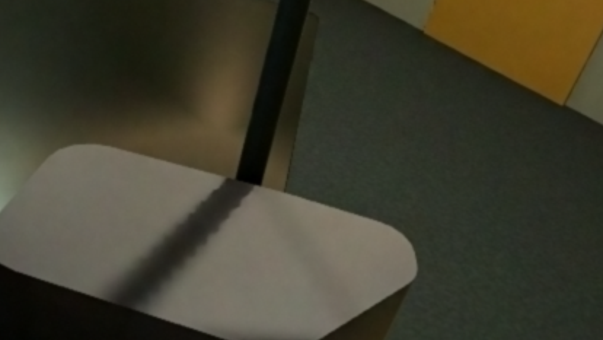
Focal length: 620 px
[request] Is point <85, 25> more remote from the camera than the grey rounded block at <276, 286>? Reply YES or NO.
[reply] YES.
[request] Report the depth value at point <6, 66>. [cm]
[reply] Point <6, 66> sits about 58.5 centimetres away.
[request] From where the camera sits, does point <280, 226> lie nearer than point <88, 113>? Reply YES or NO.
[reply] YES.
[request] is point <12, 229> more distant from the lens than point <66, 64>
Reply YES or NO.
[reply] NO.
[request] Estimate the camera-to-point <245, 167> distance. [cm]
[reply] Close to 35.6 centimetres.
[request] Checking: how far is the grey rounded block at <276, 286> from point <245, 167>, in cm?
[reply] Approximately 8.8 centimetres.
